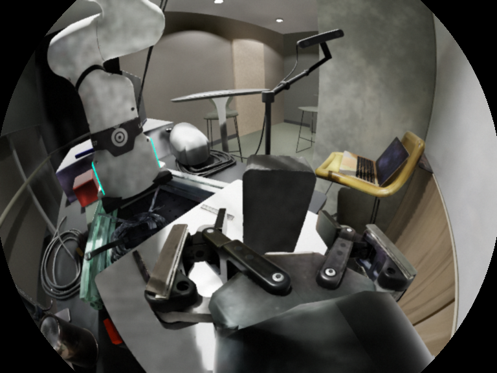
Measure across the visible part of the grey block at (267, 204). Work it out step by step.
Actual size ≈ 5.1 cm
Edge pixels: (242, 204), (308, 206)
Apparent size = sqrt((308 - 242)^2 + (206 - 204)^2) = 66 px
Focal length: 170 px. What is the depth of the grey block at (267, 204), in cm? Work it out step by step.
Distance from the camera = focal length * actual size / apparent size = 170 * 5.1 / 66 = 13.1 cm
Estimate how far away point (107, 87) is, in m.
0.193
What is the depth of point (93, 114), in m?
0.202
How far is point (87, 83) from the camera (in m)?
0.166
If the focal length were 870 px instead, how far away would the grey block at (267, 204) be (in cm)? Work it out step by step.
Distance from the camera = focal length * actual size / apparent size = 870 * 5.1 / 66 = 67.2 cm
